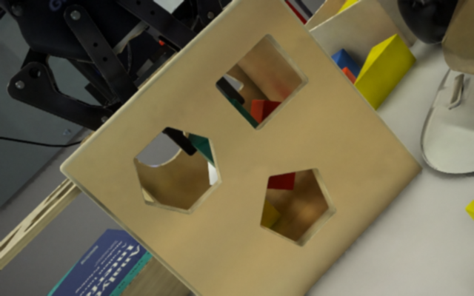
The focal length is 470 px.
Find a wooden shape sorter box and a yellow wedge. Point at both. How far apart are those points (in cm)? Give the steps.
Wooden shape sorter box: pixel (247, 40), depth ≈ 24.0 cm
Yellow wedge: pixel (375, 88), depth ≈ 38.0 cm
Difference in the image plane ≈ 10.6 cm
Depth difference = 38.0 − 24.0 = 14.0 cm
Distance = √(difference in the image plane² + depth difference²) = √(10.6² + 14.0²) = 17.6 cm
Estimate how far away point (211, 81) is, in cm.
23.8
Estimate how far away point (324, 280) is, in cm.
26.0
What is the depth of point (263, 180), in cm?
24.9
